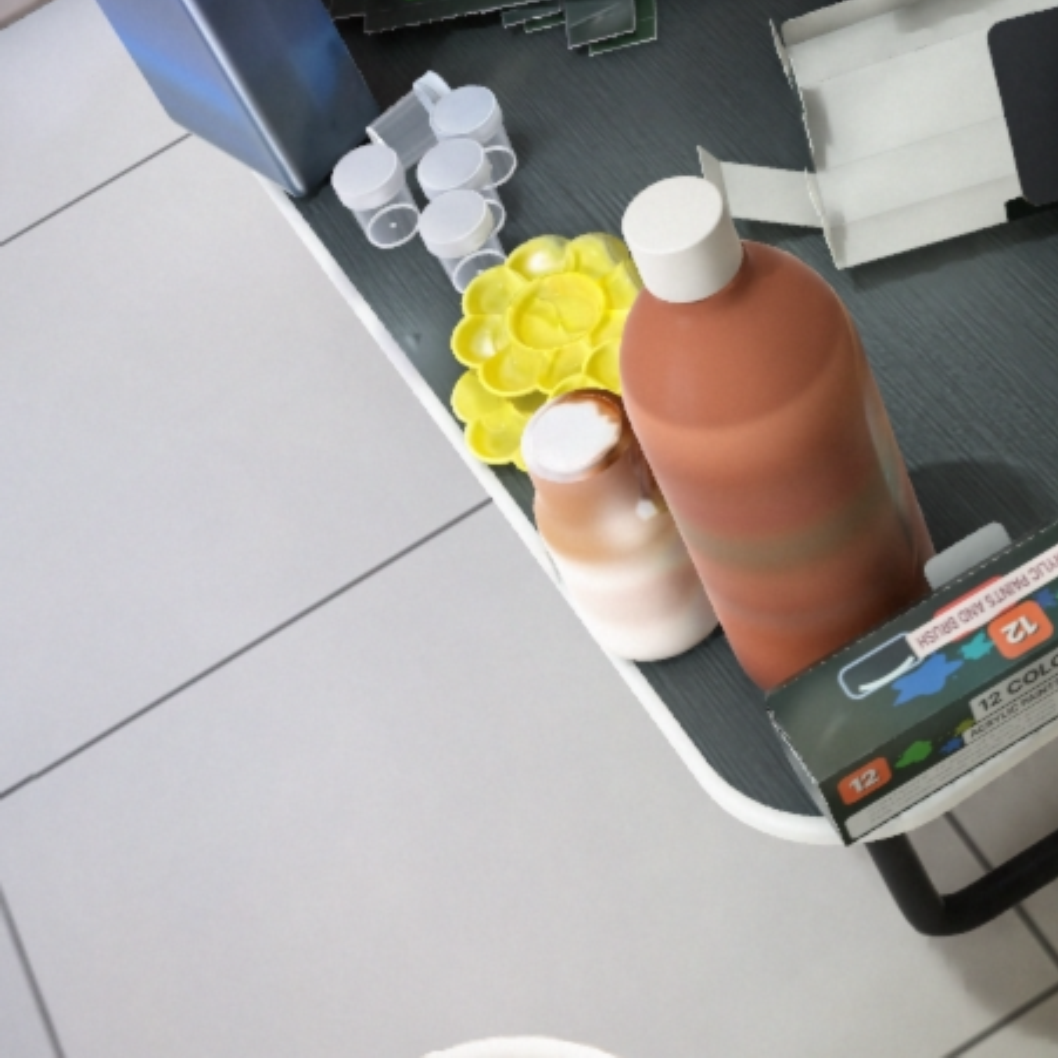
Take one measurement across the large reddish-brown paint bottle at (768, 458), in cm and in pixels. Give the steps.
True size ≈ 7.3 cm
Edges: (667, 504), (884, 406)
Apparent size = √((884 − 667)² + (504 − 406)²) = 238 px
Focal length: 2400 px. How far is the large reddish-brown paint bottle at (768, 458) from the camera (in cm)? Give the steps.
Distance from the camera = focal length × true size ÷ apparent size = 2400 × 7.3 ÷ 238 = 73.6 cm
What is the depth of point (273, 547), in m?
1.276
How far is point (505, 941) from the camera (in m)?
1.086
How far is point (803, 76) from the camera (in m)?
0.984
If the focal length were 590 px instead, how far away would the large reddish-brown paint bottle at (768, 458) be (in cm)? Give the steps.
Distance from the camera = focal length × true size ÷ apparent size = 590 × 7.3 ÷ 238 = 18.1 cm
